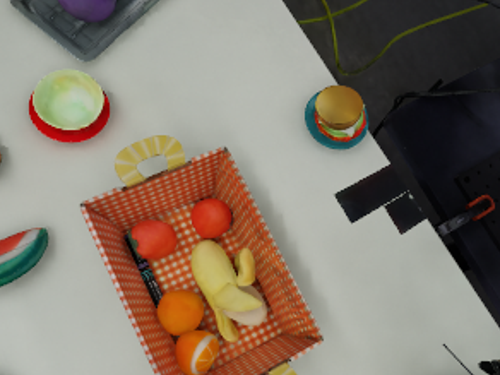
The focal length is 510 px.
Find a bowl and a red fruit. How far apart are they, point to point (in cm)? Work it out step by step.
Bowl: at (67, 98), depth ≈ 68.3 cm
Red fruit: at (163, 238), depth ≈ 61.9 cm
Offset across the image ≈ 23.6 cm
Depth offset = 68.3 − 61.9 = 6.4 cm
Total distance = √(offset across the image² + depth offset²) = √(23.6² + 6.4²) = 24.5 cm
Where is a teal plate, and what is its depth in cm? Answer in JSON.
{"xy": [314, 127], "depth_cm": 75.7}
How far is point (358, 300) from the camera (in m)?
0.718
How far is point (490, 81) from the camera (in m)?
0.866
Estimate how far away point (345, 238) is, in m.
0.735
